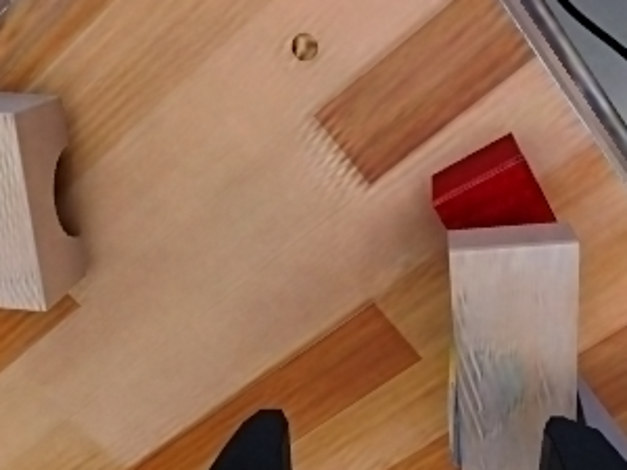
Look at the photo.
Q1. Quick one: depth of point column 222, row 5 in cm?
A1. 22.1cm

Q2. Quick one: depth of point column 308, row 174 in cm?
A2. 23.4cm

Q3. Quick one: depth of point column 34, row 86 in cm?
A3. 23.8cm

Q4. Quick one: depth of point column 207, row 63 in cm?
A4. 22.7cm

